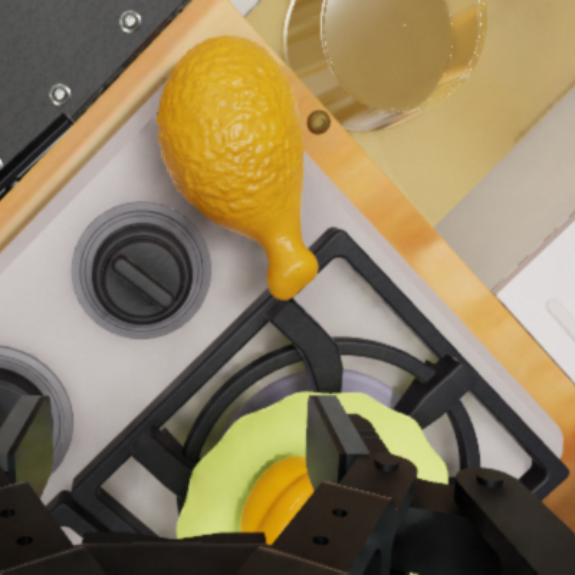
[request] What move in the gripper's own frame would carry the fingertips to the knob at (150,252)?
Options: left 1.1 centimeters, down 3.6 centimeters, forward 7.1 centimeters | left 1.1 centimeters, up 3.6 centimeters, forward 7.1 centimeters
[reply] left 1.1 centimeters, up 3.6 centimeters, forward 7.1 centimeters
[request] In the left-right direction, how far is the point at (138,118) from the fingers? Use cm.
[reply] Left 1.6 centimeters.
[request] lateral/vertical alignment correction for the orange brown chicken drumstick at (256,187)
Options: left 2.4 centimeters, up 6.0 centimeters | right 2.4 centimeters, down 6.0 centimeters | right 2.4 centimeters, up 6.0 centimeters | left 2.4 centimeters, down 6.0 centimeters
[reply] right 2.4 centimeters, up 6.0 centimeters
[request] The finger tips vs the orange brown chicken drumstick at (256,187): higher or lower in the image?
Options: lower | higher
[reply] lower
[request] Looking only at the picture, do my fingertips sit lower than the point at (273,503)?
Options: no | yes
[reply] no
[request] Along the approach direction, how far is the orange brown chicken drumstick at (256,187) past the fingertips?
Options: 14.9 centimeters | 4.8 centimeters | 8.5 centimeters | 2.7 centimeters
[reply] 4.8 centimeters
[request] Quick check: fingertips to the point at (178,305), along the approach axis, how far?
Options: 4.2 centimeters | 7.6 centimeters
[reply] 7.6 centimeters
